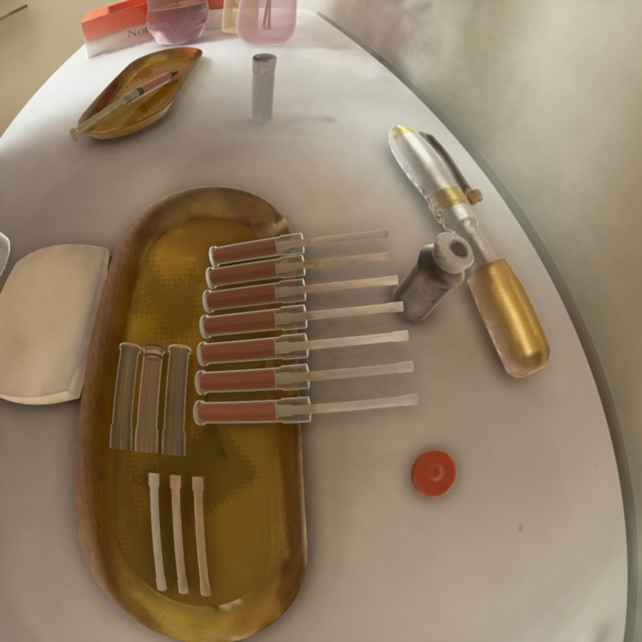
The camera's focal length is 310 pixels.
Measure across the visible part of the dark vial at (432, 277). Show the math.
True size ≈ 1.9 cm
Edges: (416, 261), (448, 293)
Size in the image = √((448 - 416)² + (293 - 261)²) = 45 px
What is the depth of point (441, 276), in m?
0.119
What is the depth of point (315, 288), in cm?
12.5
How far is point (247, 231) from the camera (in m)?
0.156
